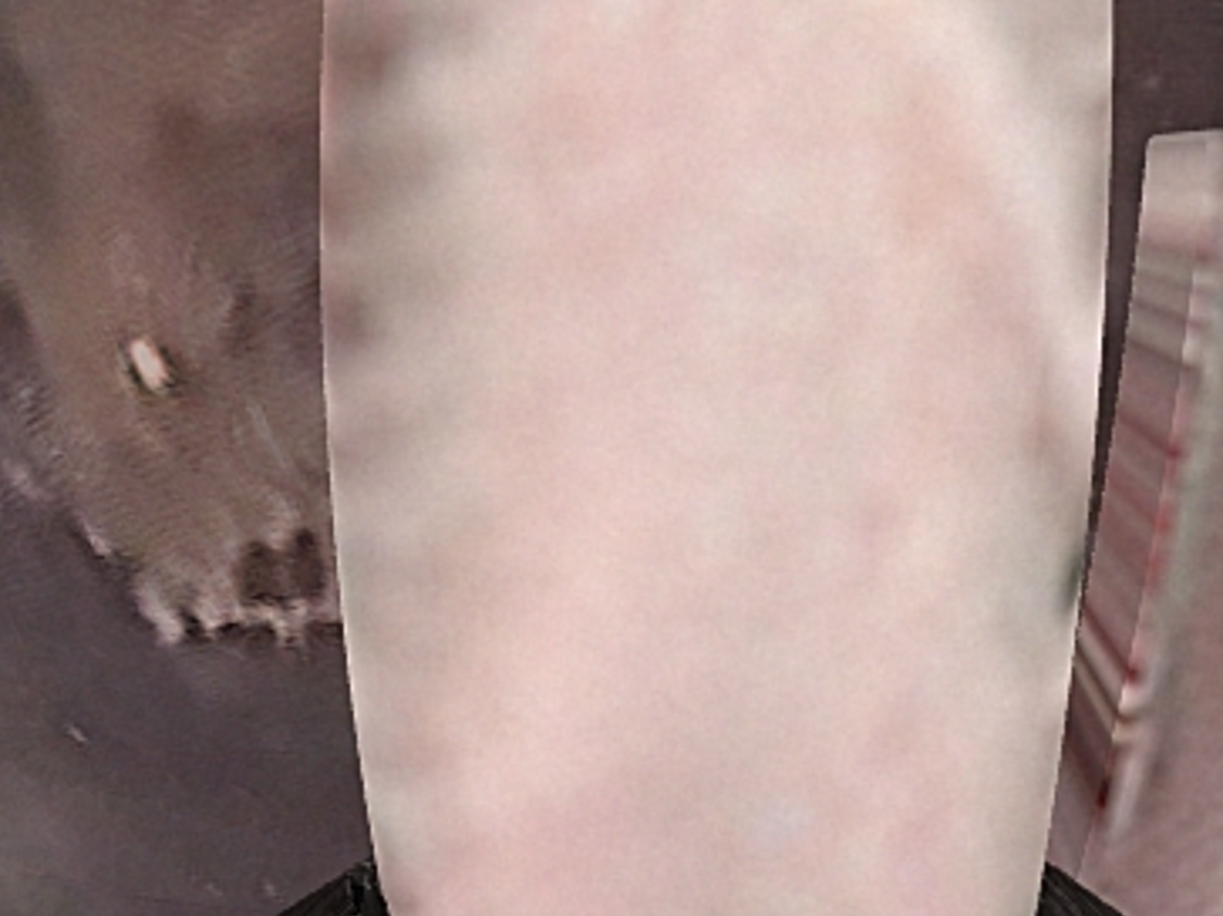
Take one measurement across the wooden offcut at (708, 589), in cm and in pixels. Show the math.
Actual size ~ 4.9 cm
Endpoints: (341, 589), (1081, 589)
Size in the image = 1081 - 341 = 740 px
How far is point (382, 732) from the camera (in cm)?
6.9
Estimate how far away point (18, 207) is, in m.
0.175
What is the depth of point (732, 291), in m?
0.065
